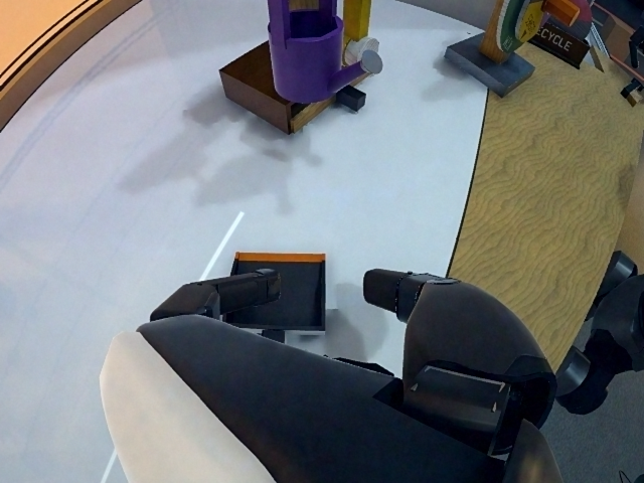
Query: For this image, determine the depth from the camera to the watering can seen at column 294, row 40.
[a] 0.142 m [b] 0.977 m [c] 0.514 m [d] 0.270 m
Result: a
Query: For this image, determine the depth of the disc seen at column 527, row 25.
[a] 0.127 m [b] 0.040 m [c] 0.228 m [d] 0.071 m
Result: c
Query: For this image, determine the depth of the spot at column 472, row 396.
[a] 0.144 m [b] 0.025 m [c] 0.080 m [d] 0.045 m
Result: d
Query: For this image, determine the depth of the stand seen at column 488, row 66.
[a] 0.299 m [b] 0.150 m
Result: a
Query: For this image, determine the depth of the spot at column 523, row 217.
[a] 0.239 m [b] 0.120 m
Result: a
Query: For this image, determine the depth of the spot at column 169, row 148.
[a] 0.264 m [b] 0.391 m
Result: a
